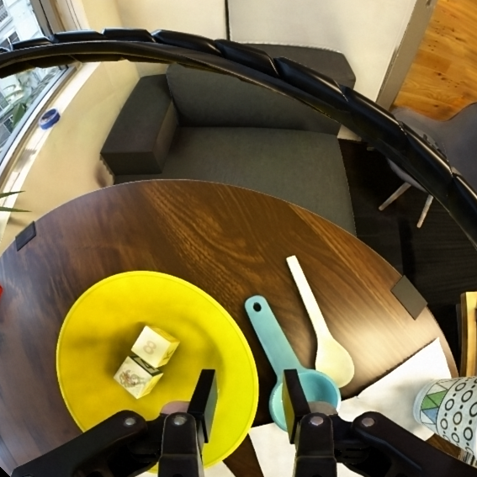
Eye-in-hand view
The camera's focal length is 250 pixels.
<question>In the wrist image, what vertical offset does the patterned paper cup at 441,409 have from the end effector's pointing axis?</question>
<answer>Down 8.9 centimetres.</answer>
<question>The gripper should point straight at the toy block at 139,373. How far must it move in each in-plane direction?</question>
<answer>Left 9.7 centimetres / down 4.9 centimetres.</answer>
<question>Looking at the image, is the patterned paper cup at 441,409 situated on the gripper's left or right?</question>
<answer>Right.</answer>
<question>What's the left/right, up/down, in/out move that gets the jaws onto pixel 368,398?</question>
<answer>Right 11.7 centimetres / down 9.2 centimetres / forward 7.0 centimetres.</answer>
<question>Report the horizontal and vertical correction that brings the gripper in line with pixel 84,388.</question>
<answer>Left 15.0 centimetres / down 6.8 centimetres.</answer>
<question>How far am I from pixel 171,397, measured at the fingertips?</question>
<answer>~14.0 centimetres.</answer>
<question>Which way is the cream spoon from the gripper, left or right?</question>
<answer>Right.</answer>
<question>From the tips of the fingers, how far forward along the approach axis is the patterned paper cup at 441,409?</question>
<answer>~1.8 centimetres.</answer>
